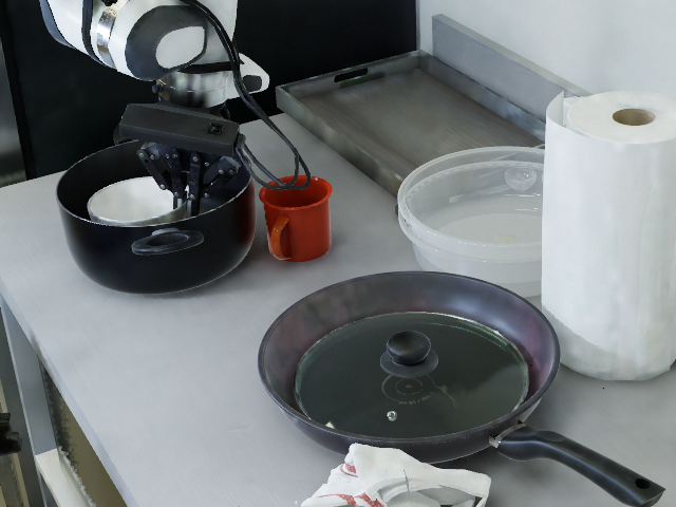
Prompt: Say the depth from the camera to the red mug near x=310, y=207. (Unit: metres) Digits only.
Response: 1.61

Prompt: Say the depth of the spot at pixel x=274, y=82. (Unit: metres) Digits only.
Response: 2.11

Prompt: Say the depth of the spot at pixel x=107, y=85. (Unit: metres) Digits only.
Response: 1.98

